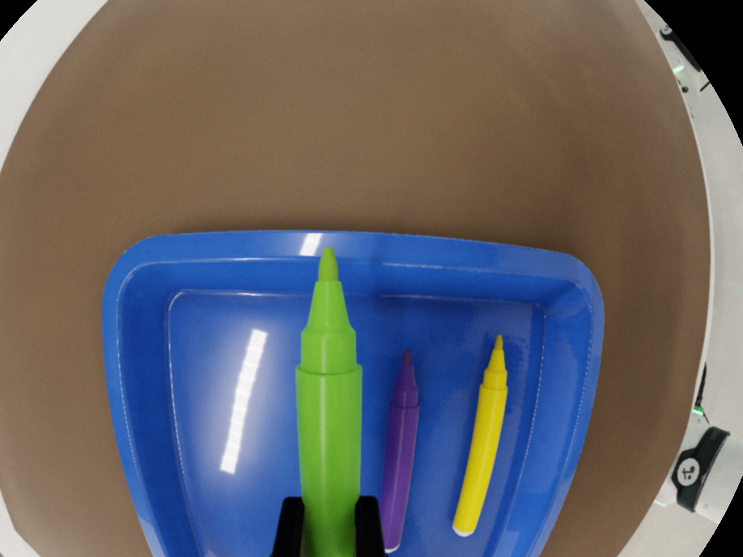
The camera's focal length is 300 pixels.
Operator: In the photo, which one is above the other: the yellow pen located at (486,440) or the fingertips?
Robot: The yellow pen located at (486,440) appears above the fingertips in the photo.
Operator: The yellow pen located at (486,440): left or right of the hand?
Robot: Should be right.
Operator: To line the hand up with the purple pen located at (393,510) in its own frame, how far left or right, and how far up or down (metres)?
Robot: It's 0.03 meters to the right and 0.05 meters down.
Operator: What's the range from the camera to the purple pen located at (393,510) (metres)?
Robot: 0.13 meters.
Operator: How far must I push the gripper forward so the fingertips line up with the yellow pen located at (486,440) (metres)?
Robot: Looks like 0.06 meters.
